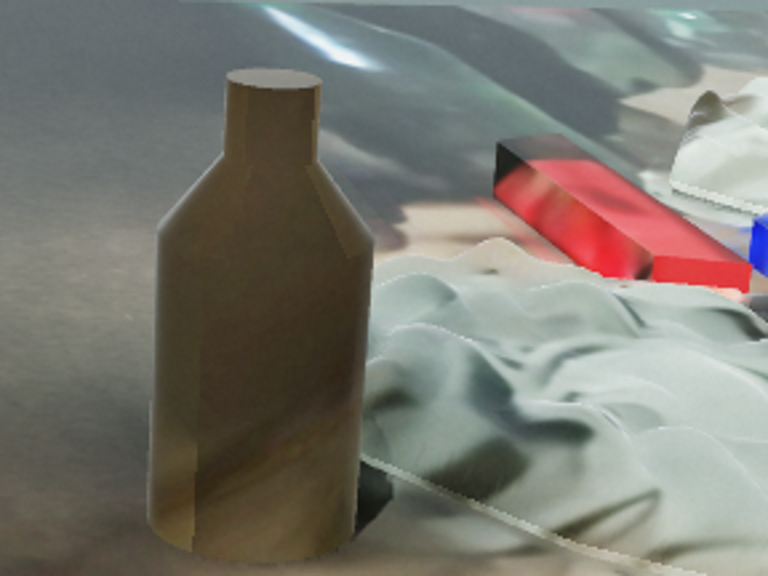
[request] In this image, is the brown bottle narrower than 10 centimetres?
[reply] Yes
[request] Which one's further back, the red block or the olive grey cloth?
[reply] The red block
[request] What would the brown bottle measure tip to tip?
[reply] 12.5 centimetres
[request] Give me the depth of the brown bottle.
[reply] 54.5 centimetres
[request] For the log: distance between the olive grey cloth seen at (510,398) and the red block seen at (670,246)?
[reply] 17.6 centimetres
